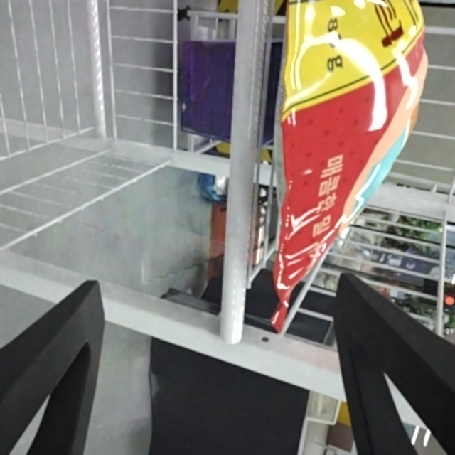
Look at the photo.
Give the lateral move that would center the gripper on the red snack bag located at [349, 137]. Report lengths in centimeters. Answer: right 5 centimeters
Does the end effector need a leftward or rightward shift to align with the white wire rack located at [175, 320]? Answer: left
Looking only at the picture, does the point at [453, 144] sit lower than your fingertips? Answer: no
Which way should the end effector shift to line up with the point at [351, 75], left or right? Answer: right
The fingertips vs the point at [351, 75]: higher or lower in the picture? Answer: lower
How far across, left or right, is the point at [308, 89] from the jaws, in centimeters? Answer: right 3 centimeters
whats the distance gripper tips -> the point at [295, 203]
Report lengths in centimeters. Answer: roughly 6 centimeters
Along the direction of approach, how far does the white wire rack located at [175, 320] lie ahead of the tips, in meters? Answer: roughly 0.08 meters
